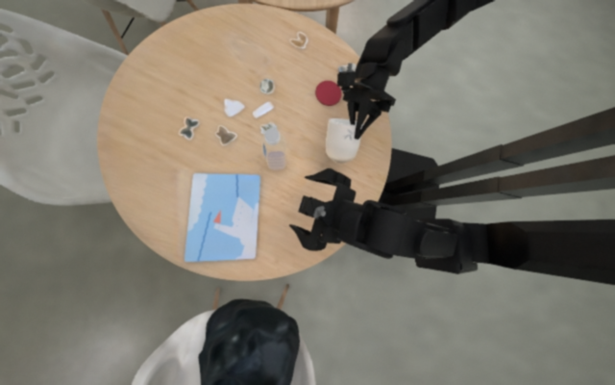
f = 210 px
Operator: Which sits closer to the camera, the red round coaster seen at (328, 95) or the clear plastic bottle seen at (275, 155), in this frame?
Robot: The clear plastic bottle
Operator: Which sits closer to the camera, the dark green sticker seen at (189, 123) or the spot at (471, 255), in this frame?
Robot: The spot at (471, 255)
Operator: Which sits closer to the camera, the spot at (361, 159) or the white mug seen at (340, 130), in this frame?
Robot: The white mug seen at (340, 130)
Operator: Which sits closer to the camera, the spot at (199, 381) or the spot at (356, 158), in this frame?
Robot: The spot at (356, 158)
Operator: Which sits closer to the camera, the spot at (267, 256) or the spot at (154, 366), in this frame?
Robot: The spot at (267, 256)
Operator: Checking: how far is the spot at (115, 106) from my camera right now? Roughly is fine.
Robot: Approximately 63 centimetres
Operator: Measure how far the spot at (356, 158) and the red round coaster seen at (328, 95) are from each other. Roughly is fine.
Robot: Approximately 23 centimetres
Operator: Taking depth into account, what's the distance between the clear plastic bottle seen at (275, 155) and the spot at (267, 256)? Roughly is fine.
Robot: Approximately 31 centimetres
